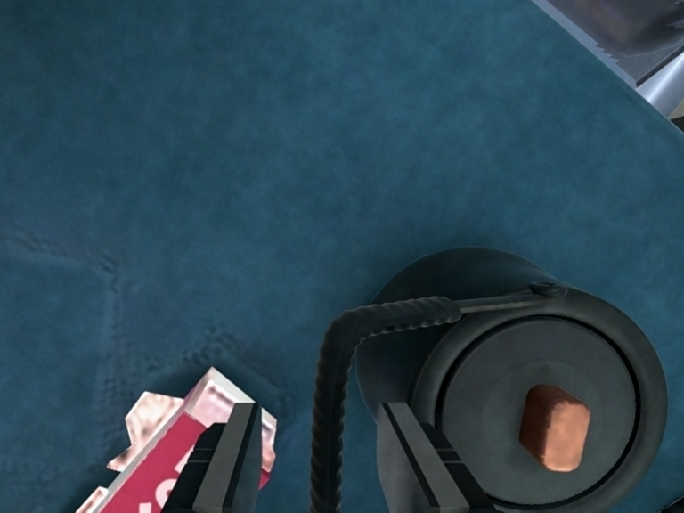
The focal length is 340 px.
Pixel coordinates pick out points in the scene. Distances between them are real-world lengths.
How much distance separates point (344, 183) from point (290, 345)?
0.081 metres

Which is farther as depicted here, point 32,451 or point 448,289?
point 32,451

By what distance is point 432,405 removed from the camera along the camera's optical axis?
106 mm

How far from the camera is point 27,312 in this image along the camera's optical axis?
14.6 cm

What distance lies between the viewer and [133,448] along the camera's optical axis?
130 millimetres

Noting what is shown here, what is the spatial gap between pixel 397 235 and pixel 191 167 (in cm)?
10.0

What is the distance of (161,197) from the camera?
14.9 cm

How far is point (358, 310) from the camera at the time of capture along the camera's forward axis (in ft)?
0.261

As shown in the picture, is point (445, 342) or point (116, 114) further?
point (116, 114)

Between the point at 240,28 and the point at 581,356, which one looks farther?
the point at 240,28

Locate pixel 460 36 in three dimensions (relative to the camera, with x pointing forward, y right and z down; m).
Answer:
(0.160, 0.051, -0.097)

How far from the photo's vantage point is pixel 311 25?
0.495 feet

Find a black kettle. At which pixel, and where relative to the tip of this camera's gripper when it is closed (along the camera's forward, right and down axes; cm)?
(453, 282), offset (3.3, 4.3, -4.1)

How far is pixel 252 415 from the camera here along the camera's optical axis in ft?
0.274

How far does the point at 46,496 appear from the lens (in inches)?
6.13

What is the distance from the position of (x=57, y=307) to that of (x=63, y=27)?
12.6 centimetres

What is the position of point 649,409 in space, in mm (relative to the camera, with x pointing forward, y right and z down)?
(114, 90, 45)

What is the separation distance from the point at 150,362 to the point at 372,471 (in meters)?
0.123
